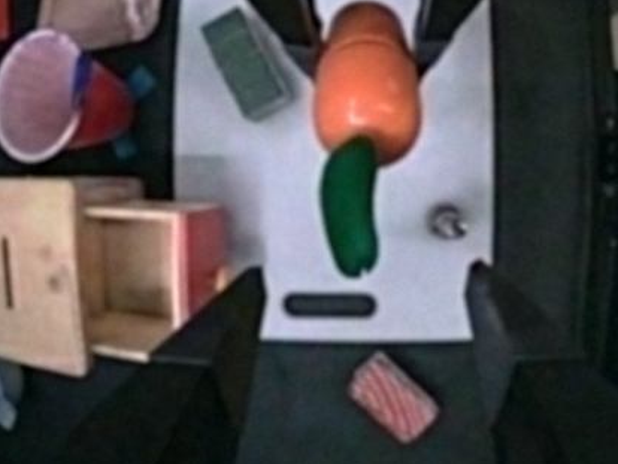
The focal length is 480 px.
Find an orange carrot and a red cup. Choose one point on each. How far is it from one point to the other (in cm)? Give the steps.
Orange carrot: at (359, 76), depth ≈ 15.0 cm
Red cup: at (33, 70), depth ≈ 30.6 cm
Gap in the image plane ≈ 28.3 cm
Depth gap = 30.6 − 15.0 = 15.6 cm
Distance = √(gap in the image plane² + depth gap²) = √(28.3² + 15.6²) = 32.3 cm
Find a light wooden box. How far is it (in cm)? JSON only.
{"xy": [29, 284], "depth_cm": 29.3}
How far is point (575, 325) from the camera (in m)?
0.409
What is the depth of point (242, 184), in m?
0.393
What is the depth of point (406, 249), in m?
0.396
